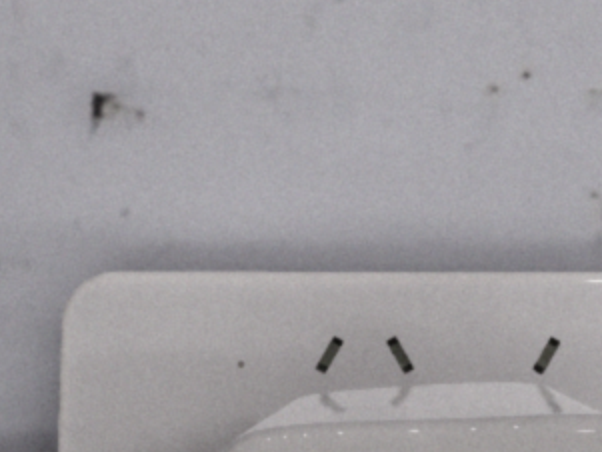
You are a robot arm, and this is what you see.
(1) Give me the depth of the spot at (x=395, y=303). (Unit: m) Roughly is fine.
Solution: 0.17
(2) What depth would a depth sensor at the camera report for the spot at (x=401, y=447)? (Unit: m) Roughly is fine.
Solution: 0.09
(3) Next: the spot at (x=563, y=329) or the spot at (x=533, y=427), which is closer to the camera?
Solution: spot at (x=533, y=427)
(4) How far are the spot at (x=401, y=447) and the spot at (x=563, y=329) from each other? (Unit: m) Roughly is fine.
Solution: 0.08
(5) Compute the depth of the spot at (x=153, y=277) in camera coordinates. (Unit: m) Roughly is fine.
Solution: 0.18
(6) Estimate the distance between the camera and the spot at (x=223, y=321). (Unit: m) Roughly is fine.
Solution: 0.17
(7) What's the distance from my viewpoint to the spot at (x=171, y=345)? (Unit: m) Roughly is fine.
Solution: 0.18
